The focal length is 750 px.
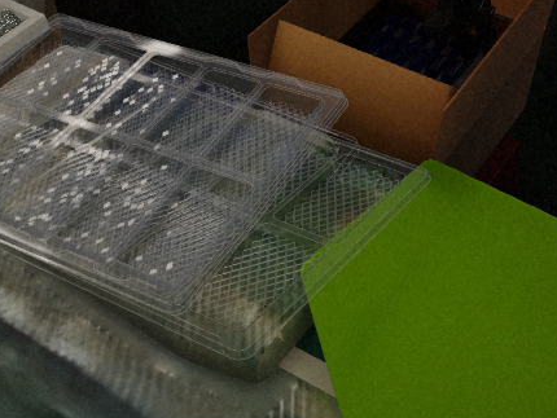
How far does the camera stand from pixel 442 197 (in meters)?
1.021

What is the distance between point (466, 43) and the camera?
1469 mm

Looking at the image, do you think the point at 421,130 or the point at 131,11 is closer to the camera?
the point at 421,130

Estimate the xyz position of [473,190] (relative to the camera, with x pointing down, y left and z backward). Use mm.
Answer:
(-25, -270, -1031)

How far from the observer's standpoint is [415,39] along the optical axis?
165.6 cm

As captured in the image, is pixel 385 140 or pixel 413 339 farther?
pixel 385 140

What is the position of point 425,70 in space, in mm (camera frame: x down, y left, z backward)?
(-292, -310, -1567)

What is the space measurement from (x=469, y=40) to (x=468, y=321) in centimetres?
77.7

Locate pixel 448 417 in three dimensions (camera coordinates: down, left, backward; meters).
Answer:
(0.220, -0.180, -0.788)

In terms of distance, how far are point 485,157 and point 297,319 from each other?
0.830 metres

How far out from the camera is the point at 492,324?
874 mm

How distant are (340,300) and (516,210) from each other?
29.3 cm

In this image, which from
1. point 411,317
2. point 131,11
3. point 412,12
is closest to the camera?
point 411,317

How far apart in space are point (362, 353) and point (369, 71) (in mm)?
564

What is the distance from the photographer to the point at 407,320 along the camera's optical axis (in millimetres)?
875

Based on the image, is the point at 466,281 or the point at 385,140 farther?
the point at 385,140

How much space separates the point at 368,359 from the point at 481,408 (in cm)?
13.0

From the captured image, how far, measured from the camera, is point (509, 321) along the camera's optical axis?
87.7 cm

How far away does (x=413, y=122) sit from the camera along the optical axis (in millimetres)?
1224

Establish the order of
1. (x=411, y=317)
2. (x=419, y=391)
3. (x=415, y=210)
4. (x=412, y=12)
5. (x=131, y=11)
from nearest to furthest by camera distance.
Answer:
(x=419, y=391) < (x=411, y=317) < (x=415, y=210) < (x=131, y=11) < (x=412, y=12)

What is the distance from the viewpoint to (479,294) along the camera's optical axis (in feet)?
2.966

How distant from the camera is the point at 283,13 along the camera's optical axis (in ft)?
4.338
